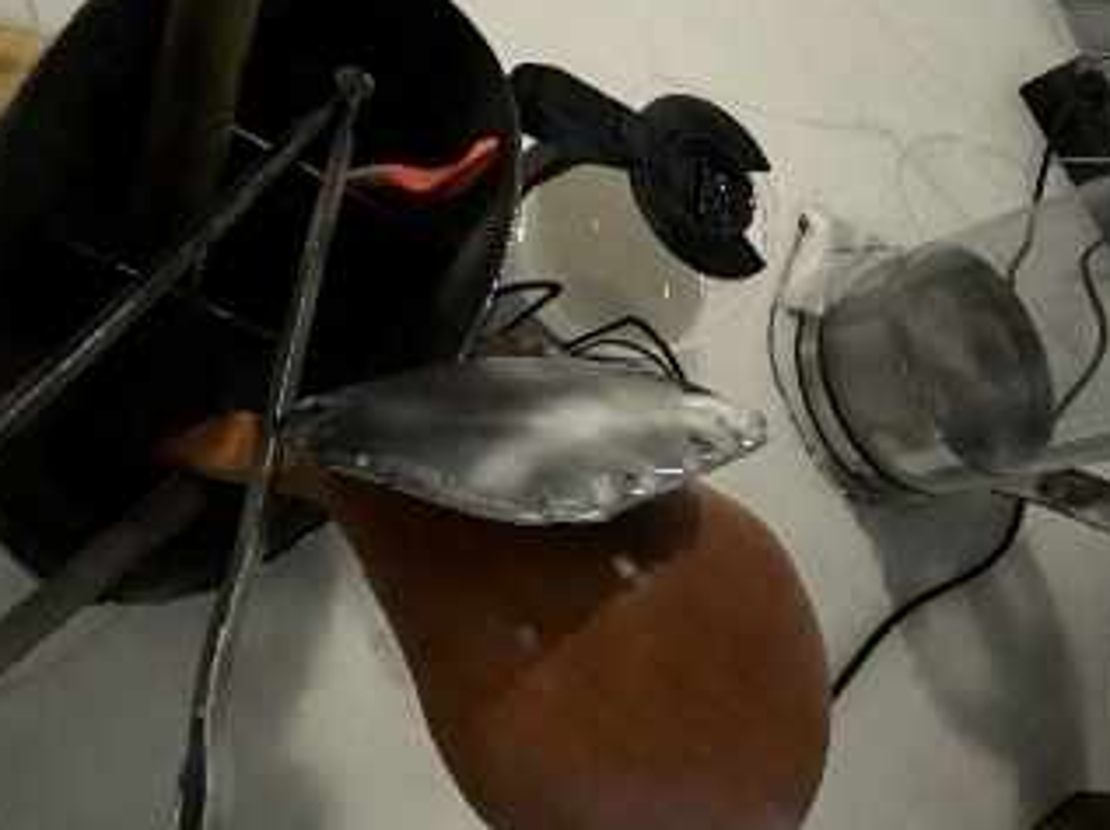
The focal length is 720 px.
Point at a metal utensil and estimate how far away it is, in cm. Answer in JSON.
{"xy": [530, 429], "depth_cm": 10.7}
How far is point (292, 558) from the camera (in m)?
0.303
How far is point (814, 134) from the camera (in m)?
0.544
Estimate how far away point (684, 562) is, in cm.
12.1
